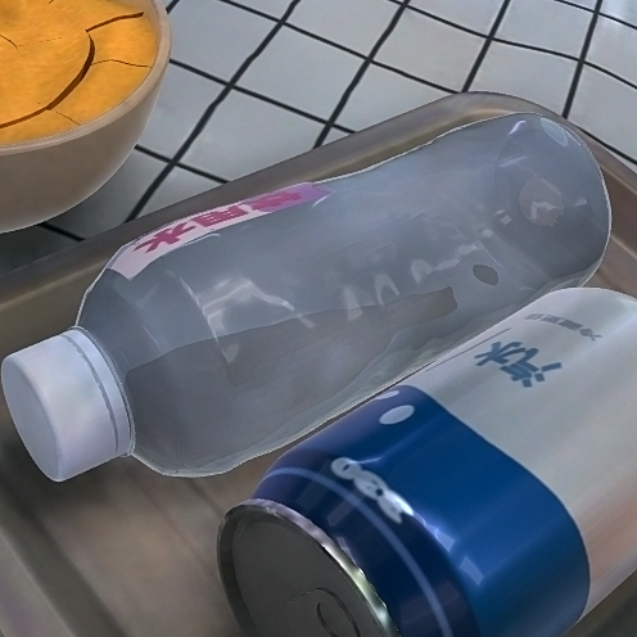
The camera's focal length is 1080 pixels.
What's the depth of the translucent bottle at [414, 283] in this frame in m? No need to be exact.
0.26 m
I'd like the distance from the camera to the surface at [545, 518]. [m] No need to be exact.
0.20 m
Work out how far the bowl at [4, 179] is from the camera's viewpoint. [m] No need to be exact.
0.26 m
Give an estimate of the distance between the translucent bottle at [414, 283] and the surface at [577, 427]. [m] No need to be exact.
0.06 m
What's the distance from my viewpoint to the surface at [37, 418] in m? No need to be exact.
0.23 m
